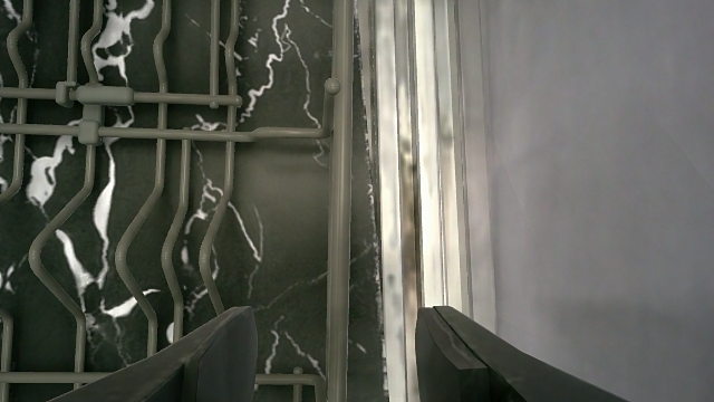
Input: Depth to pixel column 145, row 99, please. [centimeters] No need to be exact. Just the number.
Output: 23
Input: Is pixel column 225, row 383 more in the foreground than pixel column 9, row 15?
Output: Yes
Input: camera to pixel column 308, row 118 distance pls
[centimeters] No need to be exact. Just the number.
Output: 25
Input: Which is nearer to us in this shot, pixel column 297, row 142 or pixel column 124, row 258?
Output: pixel column 124, row 258
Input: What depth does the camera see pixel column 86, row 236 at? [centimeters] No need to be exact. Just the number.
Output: 24
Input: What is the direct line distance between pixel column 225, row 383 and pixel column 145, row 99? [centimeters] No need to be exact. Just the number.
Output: 17
